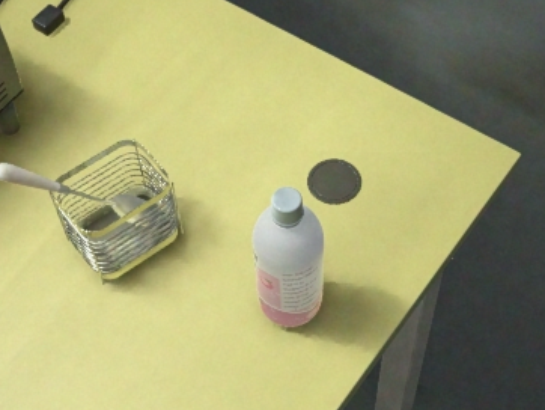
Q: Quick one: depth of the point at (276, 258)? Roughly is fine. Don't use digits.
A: Ninety-five centimetres
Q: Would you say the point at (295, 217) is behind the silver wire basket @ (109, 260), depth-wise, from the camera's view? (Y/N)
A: N
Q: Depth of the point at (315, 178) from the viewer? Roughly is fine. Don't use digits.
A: One hundred sixteen centimetres
